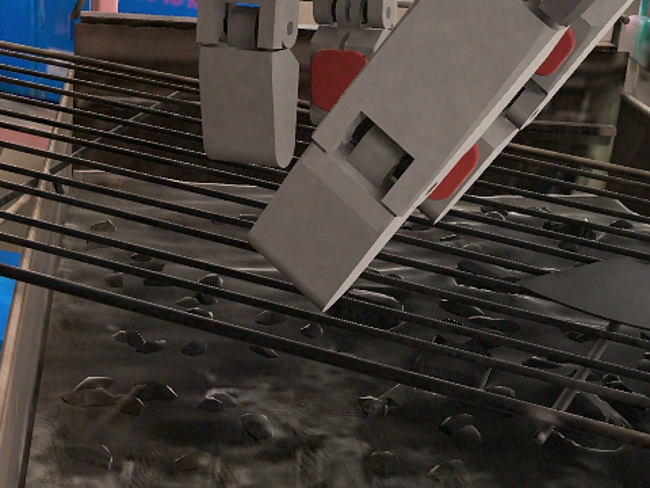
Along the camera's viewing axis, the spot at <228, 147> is 559 mm out.
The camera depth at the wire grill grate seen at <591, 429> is 382 mm.
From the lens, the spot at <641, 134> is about 822 mm away.
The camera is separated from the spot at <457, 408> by 510 mm.
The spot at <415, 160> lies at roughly 383 mm from the camera.
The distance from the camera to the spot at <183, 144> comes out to 830 mm.
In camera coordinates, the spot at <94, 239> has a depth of 505 mm.
